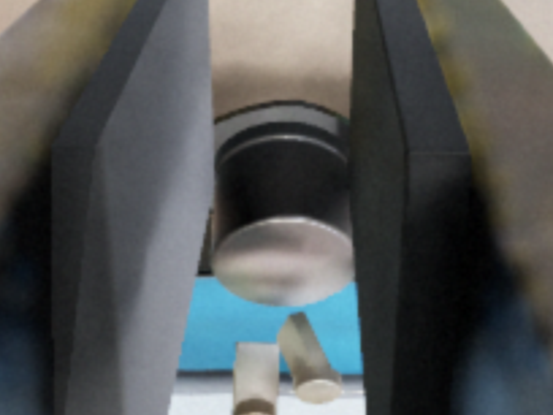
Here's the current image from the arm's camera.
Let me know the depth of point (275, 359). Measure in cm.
It's roughly 11 centimetres from the lens.

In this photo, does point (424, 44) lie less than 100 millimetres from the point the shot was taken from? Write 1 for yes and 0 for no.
1

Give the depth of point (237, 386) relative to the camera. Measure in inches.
4 inches from the camera.

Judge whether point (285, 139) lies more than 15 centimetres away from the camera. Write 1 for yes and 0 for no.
0

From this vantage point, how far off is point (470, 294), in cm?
About 4 centimetres from the camera.

